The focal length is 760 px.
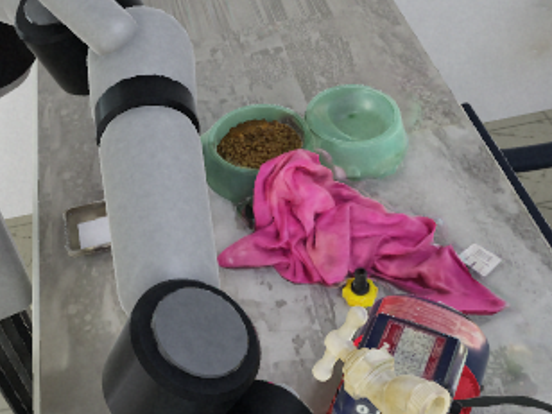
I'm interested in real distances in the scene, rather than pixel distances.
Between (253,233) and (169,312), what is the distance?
59.2 cm

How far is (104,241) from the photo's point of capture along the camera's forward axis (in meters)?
0.95

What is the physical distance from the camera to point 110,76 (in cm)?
44.6

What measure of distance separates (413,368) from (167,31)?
0.36 metres

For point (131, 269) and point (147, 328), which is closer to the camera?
point (147, 328)

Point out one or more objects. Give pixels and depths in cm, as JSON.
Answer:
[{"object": "pink cloth", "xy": [287, 203], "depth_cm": 94.7}]

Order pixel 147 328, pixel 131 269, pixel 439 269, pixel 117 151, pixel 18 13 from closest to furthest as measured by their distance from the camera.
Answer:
1. pixel 147 328
2. pixel 131 269
3. pixel 117 151
4. pixel 18 13
5. pixel 439 269

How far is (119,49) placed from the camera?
0.45m

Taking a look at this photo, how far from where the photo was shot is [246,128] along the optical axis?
3.396 ft

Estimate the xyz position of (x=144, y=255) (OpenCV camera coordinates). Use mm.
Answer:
(-66, 24, 373)

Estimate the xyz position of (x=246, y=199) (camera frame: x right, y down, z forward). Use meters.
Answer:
(-0.039, -0.009, 0.967)

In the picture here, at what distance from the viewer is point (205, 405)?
332 millimetres

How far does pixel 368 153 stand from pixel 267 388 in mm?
637

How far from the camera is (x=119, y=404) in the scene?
13.92 inches

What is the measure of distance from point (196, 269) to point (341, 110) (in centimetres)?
72.7

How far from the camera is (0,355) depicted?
47.50 inches

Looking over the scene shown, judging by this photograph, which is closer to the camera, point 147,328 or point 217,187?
point 147,328

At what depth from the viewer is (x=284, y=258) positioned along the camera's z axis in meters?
0.92
